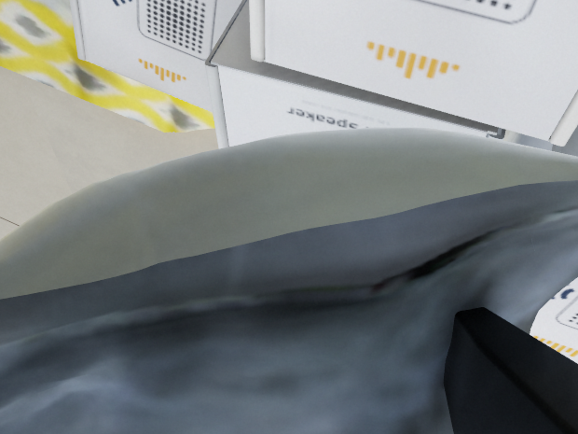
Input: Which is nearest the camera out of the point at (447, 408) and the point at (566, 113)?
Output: point at (447, 408)
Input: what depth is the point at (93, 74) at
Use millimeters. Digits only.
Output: 608
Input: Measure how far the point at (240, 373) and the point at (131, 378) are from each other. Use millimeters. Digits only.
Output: 13
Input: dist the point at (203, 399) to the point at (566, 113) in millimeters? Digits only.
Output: 199
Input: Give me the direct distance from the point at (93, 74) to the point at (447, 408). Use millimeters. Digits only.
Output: 581
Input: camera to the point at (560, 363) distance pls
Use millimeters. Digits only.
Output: 69
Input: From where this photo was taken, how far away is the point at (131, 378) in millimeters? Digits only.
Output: 72
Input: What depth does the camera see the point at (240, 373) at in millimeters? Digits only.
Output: 78
